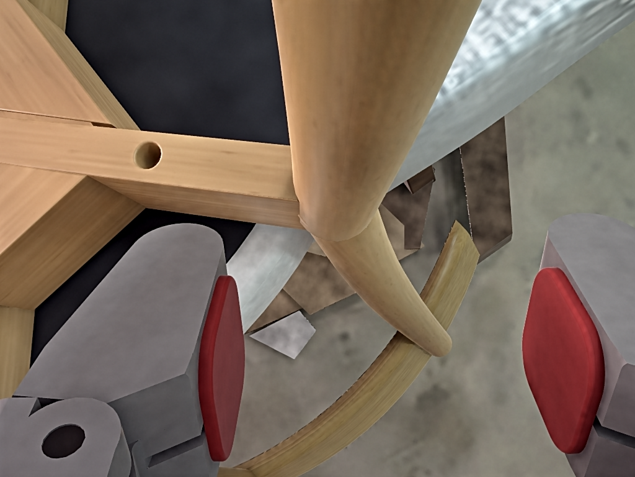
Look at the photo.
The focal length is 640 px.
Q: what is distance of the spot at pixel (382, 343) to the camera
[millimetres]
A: 1105
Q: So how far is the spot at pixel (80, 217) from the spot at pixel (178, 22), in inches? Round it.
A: 5
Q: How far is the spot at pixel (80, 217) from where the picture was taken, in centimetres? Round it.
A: 32
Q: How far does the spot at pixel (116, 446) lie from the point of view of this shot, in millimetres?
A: 91
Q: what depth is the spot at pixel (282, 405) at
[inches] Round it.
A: 44
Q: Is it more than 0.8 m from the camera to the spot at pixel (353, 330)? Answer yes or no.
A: yes
